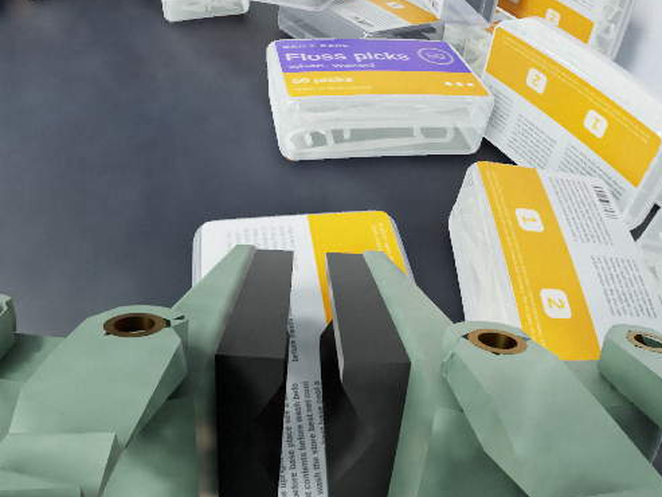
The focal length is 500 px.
Range to pixel <261, 439>?
[a] 0.059 metres
[b] 0.033 metres
[c] 0.106 metres
a
What's the depth of pixel <625, 161> in this frame?
[a] 0.081 metres
[b] 0.300 metres
[c] 0.156 metres
c
What's the spatial distance between pixel <459, 290> and pixel <149, 453>?
[a] 0.132 metres
[b] 0.033 metres
[c] 0.066 metres
a
Which is more close to camera, pixel <459, 290> or pixel <149, 453>?
[a] pixel <149, 453>
[b] pixel <459, 290>
a
